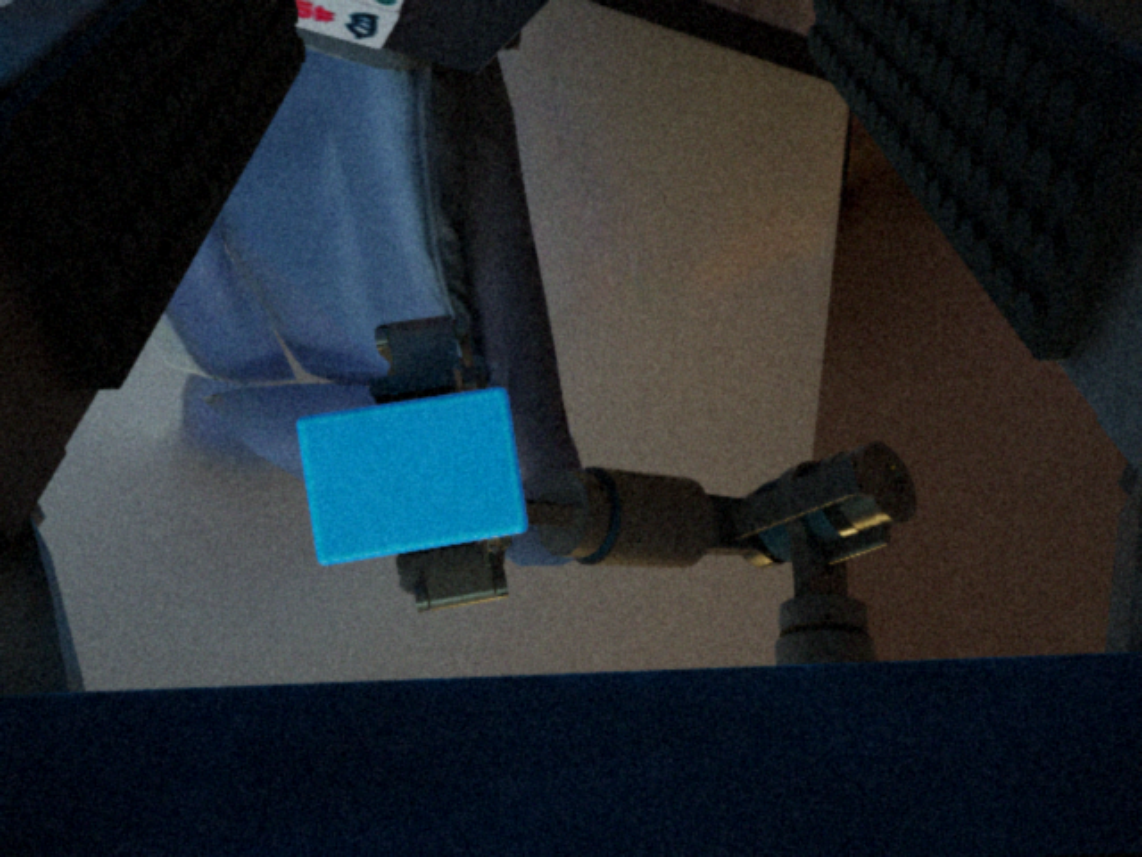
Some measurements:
For a two-finger grasp, how wide is the mahjong tile at (x=470, y=468)? -> Approx. 3.6 cm.
How long is the mahjong tile at (x=470, y=468) at its longest point? -> Approx. 5.0 cm.
I want to know how far the mahjong tile at (x=470, y=468) is from the camera. -> Approx. 22.0 cm.
